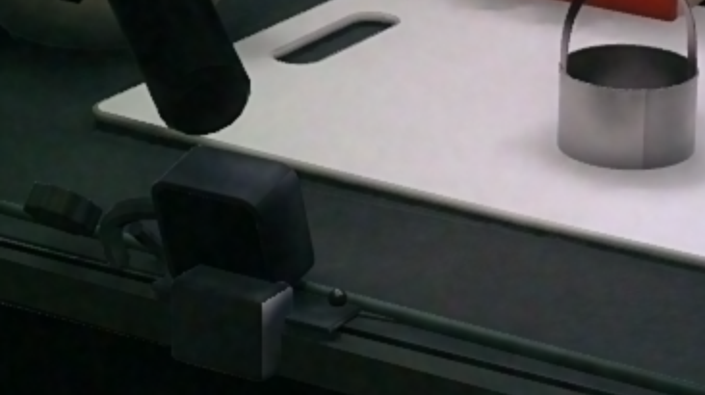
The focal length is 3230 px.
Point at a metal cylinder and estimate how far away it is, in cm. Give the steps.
Location: (650, 116)
Endpoints: (559, 65), (699, 69)
Size in pixels = sqrt((699 - 559)^2 + (69 - 65)^2) = 140 px
True size ≈ 5.6 cm
Depth = focal length * true size / size in pixels = 3230 * 5.6 / 140 = 129.2 cm
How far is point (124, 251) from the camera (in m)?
1.16
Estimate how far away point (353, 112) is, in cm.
130.9
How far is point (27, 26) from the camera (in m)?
1.37
